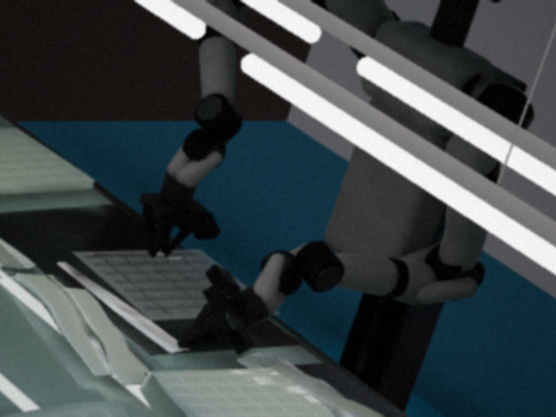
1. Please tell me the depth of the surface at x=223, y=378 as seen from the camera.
3.25 m.
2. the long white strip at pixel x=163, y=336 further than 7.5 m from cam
No.
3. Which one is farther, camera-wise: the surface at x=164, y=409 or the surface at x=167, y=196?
The surface at x=167, y=196.
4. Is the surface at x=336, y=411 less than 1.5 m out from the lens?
No.
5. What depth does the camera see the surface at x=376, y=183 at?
3.62 m.
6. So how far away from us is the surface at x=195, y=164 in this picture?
3.61 m.
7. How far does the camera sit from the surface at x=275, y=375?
3.31 m.
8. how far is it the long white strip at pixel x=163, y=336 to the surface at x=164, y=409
0.29 m.
